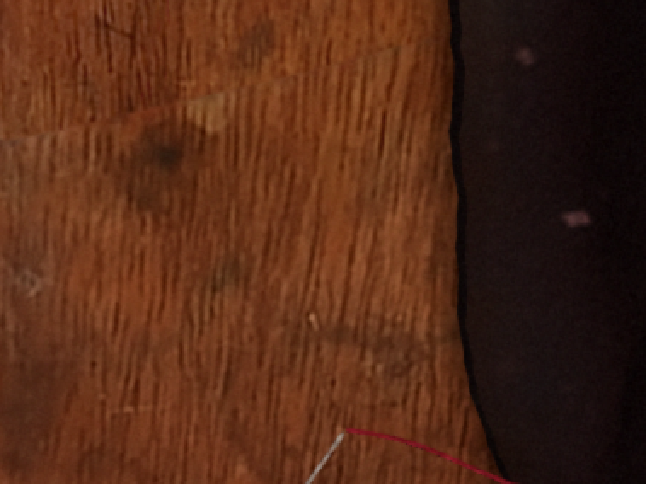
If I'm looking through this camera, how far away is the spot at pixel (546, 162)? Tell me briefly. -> Depth: 19.6 cm.
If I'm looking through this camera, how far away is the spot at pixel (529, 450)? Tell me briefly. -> Depth: 20.9 cm.
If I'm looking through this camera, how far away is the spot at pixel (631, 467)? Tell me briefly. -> Depth: 21.3 cm.
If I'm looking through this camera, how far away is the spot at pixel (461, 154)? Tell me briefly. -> Depth: 19.8 cm.
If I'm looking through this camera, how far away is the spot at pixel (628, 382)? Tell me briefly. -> Depth: 20.8 cm.
